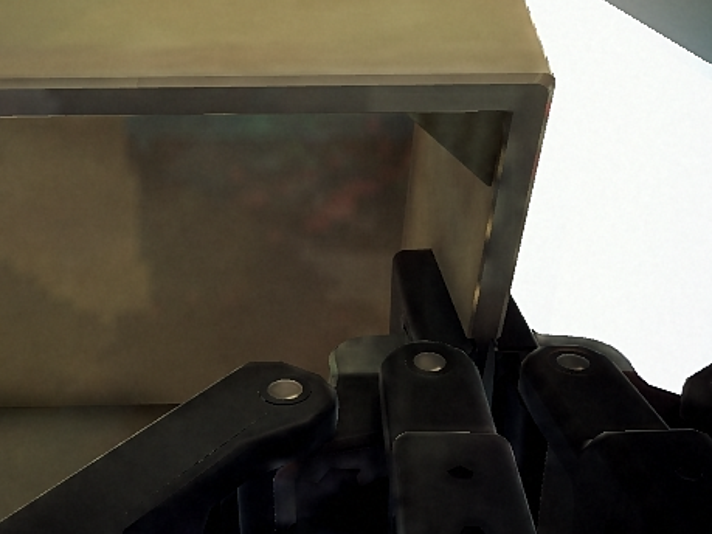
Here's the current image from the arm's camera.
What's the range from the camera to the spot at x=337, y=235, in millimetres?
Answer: 202 millimetres
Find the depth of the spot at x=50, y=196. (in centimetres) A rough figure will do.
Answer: 19 centimetres
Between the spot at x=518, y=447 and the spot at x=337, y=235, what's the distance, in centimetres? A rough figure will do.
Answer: 8 centimetres
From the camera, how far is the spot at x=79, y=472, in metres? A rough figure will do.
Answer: 0.10 metres
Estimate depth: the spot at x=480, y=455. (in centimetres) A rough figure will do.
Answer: 10 centimetres
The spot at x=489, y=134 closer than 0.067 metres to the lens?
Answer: no
